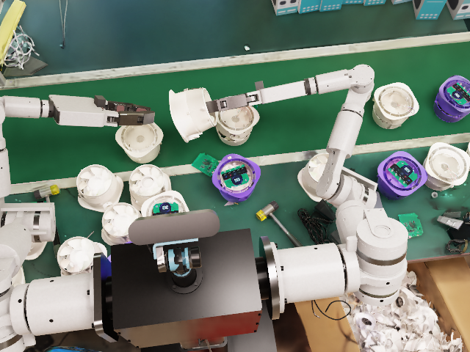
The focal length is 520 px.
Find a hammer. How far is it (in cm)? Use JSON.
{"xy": [49, 189], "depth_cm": 173.3}
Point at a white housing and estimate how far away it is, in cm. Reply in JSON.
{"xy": [393, 100], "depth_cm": 184.2}
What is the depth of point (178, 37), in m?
2.046
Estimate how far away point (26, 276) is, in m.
1.641
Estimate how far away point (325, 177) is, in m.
1.448
